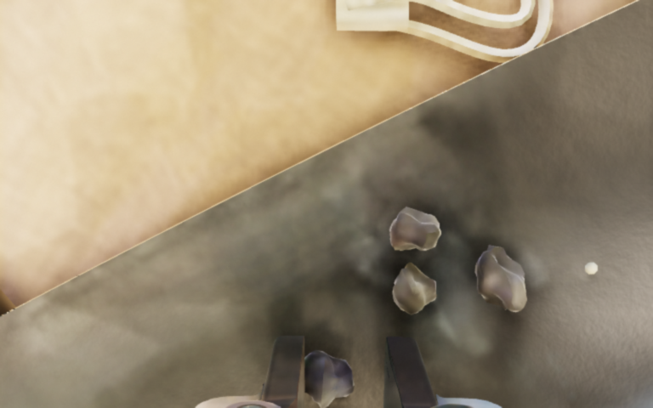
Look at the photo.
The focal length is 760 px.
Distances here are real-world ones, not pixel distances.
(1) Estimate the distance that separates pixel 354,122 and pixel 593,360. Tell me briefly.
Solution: Straight-line distance, pixel 354,122 to pixel 593,360: 78 millimeters.
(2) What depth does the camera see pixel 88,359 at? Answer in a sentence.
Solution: Seen from the camera, pixel 88,359 lies at a depth of 169 millimeters.
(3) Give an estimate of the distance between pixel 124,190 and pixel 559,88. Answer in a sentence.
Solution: The distance of pixel 124,190 from pixel 559,88 is about 104 millimeters.
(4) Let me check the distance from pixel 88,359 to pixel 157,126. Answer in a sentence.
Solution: Going straight from pixel 88,359 to pixel 157,126 covers 57 millimeters.
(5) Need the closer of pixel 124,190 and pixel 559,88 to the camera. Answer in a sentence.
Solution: Looking at pixel 124,190 and pixel 559,88, what sits nearer the lens is pixel 559,88.
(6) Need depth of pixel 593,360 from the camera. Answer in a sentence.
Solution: Pixel 593,360 has a depth from the camera of 171 millimeters.
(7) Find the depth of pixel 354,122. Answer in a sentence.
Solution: The camera sees pixel 354,122 at a depth of 184 millimeters.
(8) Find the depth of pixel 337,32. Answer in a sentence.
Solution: The depth of pixel 337,32 is 181 millimeters.
